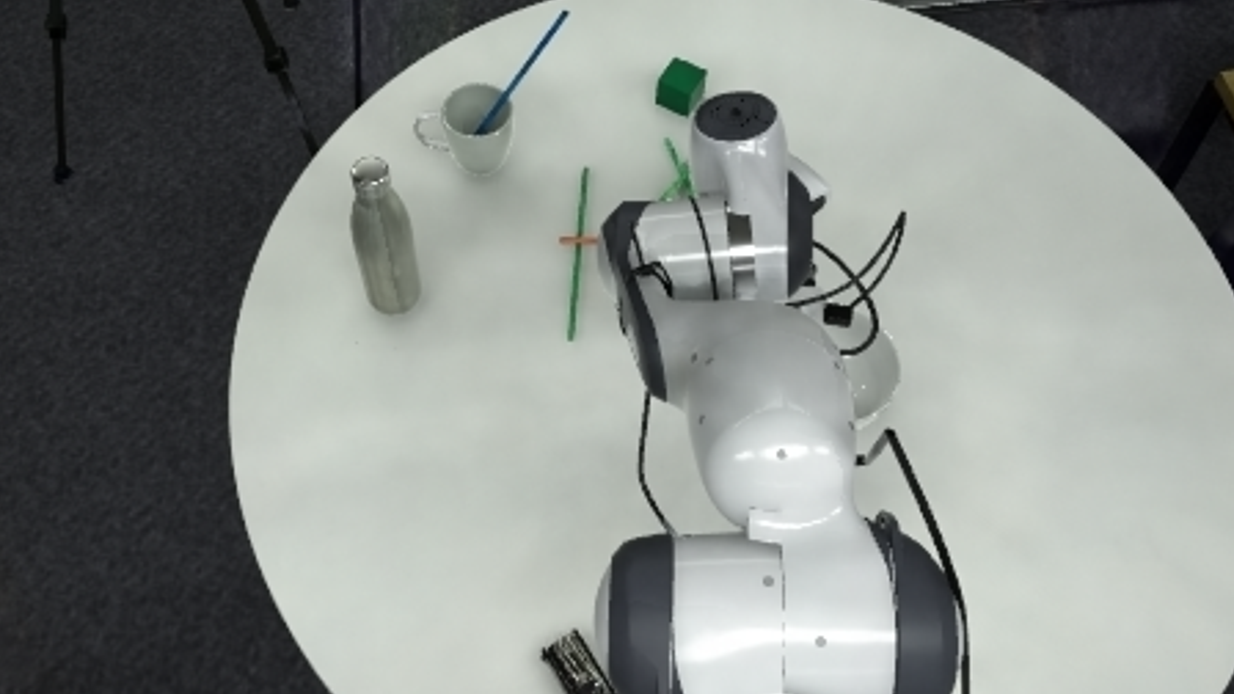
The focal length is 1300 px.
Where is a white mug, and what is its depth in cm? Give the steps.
Pixel: (488, 144)
Opposite edges: (452, 152), (495, 85)
Size in pixels = √((495 - 452)² + (152 - 85)²) = 80 px
Real size ≈ 10.3 cm
Depth = focal length × real size / size in pixels = 1300 × 10.3 / 80 = 167.4 cm
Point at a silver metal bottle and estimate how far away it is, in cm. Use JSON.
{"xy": [389, 243], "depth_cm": 143.1}
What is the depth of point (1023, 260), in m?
1.58
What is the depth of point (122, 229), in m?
2.54
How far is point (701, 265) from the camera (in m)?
1.07
